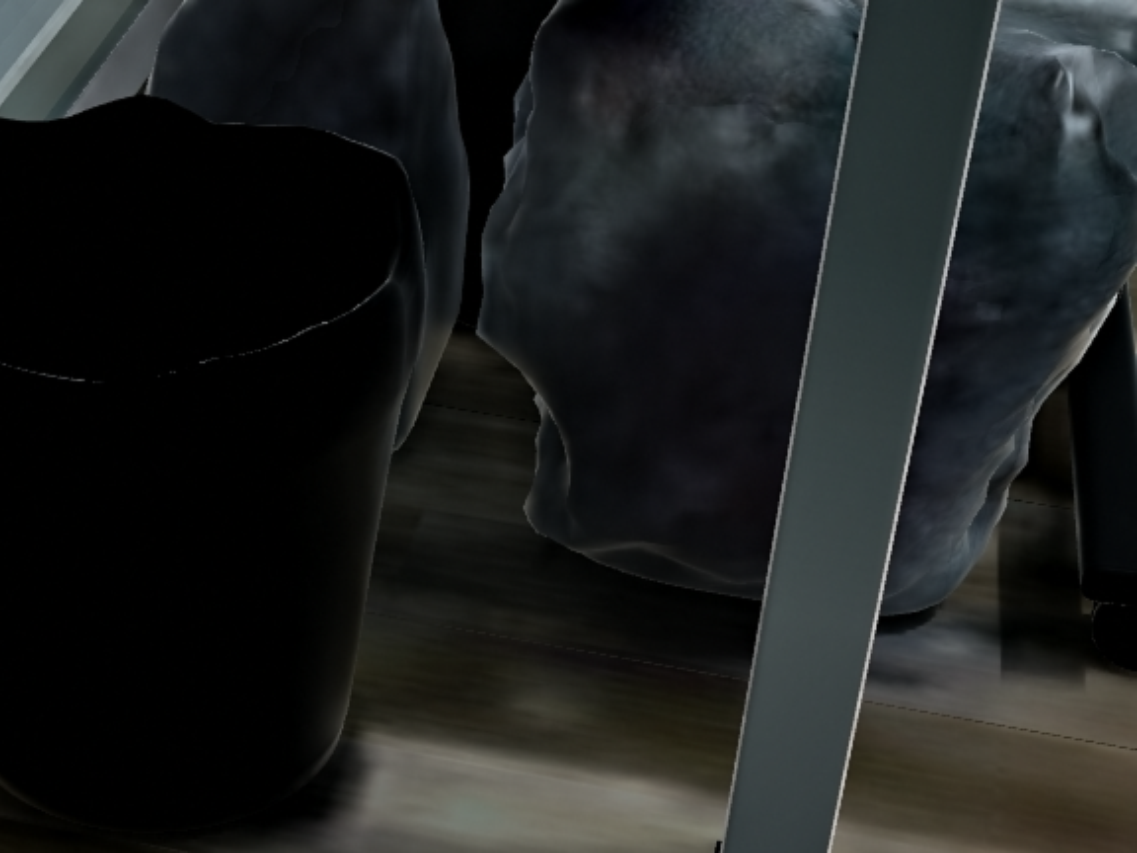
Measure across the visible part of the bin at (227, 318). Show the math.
True size ≈ 33.8 cm
Edges: (41, 811), (175, 104)
Apparent size = √((175 − 41)² + (811 − 104)²) = 720 px
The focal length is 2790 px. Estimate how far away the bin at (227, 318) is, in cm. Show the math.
Depth = focal length × true size ÷ apparent size = 2790 × 33.8 ÷ 720 = 131.0 cm
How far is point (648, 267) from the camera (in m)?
1.328
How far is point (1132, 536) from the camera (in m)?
1.404
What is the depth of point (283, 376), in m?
1.148
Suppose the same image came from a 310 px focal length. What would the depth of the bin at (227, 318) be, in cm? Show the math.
Depth = focal length × true size ÷ apparent size = 310 × 33.8 ÷ 720 = 14.6 cm
